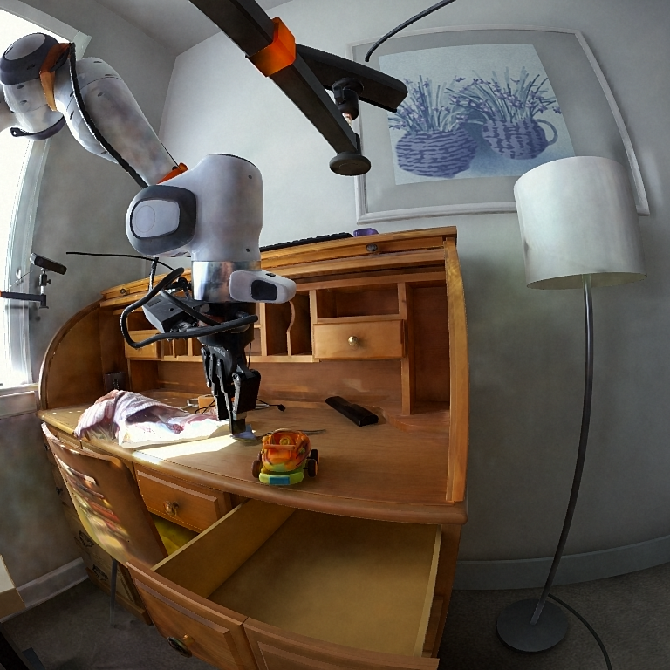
sensor-to-floor lamp at (556, 226) distance	51 centimetres.
farther from camera (the orange toy car at (284, 456) vs the black keyboard at (301, 242))	The black keyboard.
depth to the wooden chair at (100, 490)	41 centimetres.
the desk drawer at (378, 332) z distance from camera	72 centimetres.
the point at (586, 410) depth value	58 centimetres.
